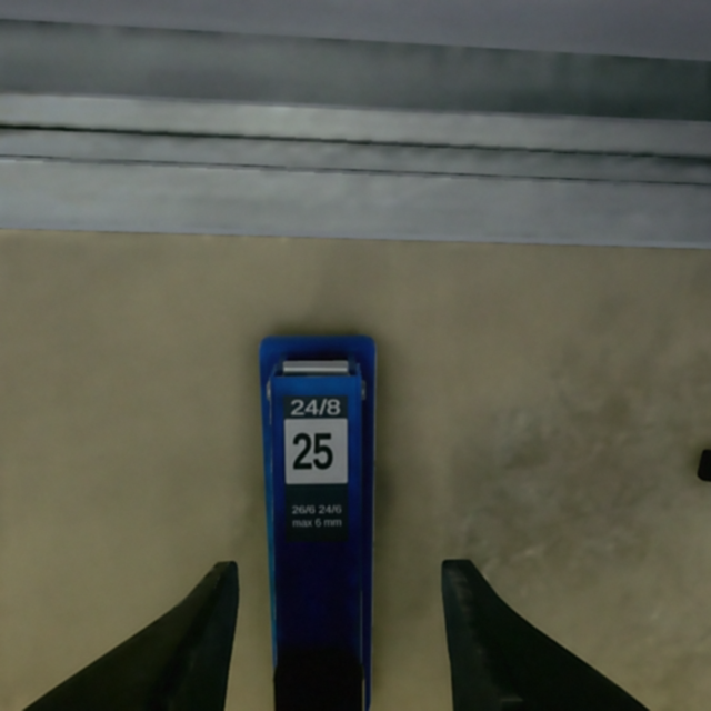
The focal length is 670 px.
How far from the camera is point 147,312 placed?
7.92 inches

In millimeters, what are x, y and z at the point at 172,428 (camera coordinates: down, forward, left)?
(23, 213, 58)

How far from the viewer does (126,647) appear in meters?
0.131

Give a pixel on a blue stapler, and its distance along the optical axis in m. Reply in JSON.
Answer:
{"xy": [334, 470], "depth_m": 0.175}

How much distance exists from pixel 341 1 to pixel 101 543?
0.599 feet

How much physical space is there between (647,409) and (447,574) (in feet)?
0.313

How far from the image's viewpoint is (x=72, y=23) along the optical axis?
22.1 centimetres

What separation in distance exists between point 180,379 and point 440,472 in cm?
9.0

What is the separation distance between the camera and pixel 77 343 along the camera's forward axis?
0.203m

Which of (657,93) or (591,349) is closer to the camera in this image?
(591,349)

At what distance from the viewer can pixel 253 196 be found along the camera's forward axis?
0.207m

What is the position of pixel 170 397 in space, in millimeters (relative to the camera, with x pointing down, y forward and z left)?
(13, 210, 58)

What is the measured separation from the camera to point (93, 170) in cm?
20.3

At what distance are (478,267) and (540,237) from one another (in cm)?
2.9

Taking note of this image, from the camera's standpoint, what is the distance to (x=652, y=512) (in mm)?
229

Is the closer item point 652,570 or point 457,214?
point 457,214

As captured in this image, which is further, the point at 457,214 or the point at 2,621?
the point at 2,621

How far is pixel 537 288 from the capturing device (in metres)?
0.203
